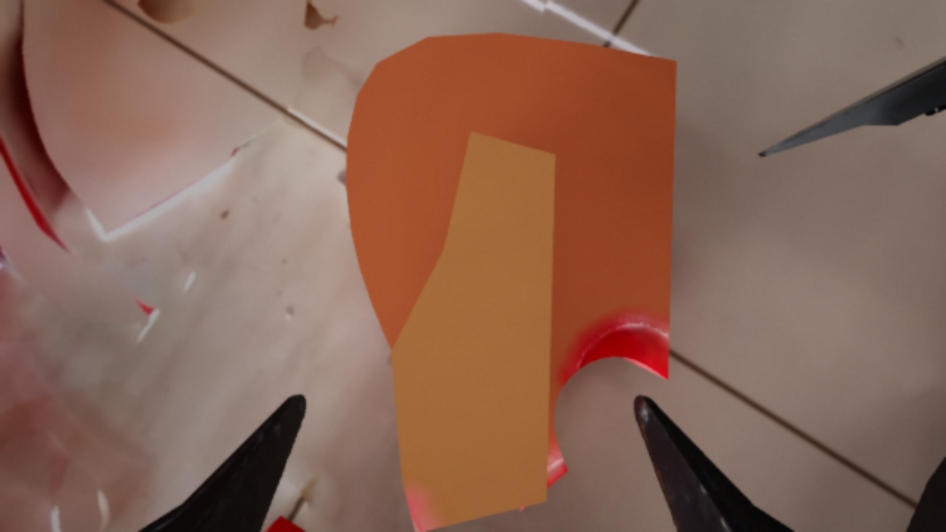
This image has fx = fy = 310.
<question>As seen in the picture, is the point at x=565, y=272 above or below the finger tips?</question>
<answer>above</answer>
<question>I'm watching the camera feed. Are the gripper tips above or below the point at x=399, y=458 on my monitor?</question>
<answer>above</answer>
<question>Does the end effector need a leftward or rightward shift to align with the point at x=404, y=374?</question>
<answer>left</answer>
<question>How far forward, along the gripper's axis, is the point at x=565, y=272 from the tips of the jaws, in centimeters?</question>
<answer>approx. 8.1 cm</answer>
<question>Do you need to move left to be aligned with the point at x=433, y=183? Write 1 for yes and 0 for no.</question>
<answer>1</answer>
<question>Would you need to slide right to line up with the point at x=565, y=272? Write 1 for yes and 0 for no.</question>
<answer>1</answer>
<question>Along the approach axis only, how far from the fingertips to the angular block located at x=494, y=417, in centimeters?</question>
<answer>approx. 0.9 cm</answer>
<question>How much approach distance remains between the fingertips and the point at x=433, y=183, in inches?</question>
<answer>approx. 4.3 in</answer>
